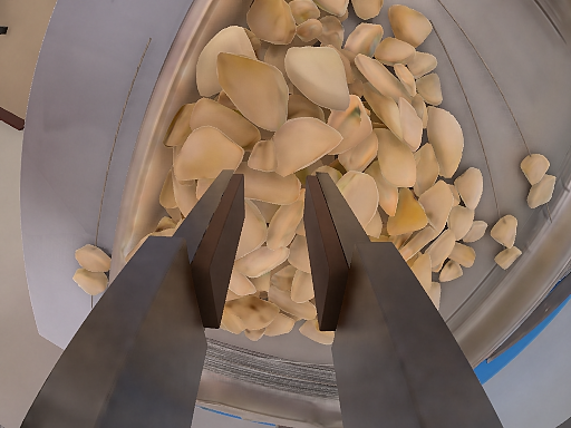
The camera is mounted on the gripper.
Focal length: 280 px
Question: Which is farther out, the loaded skewer at 531,166 or the food chunk at 418,31?
Answer: The loaded skewer is farther.

Question: What distance separates the point at 59,211 from the camera? Roughly is fine.
Answer: Looks like 0.21 m.

Question: quick q: the point at 490,1 under 0.062 m from the cam? Yes or no?
Answer: No.

Question: I need to know: is the food slice at 317,73 nearer the camera than the point at 94,149 is? Yes or no?
Answer: Yes.

Question: Quick one: depth of the point at 107,175? Roughly is fine.
Answer: Roughly 0.19 m from the viewpoint.

Question: Please compute the straight-line distance between the point at 66,208 and the food chunk at 418,31. Roughly is fine.
Answer: Just about 0.31 m.

Question: How far is it from the point at 107,175 over to the food slice at 317,73? Roughly is fine.
Answer: Just about 0.18 m.

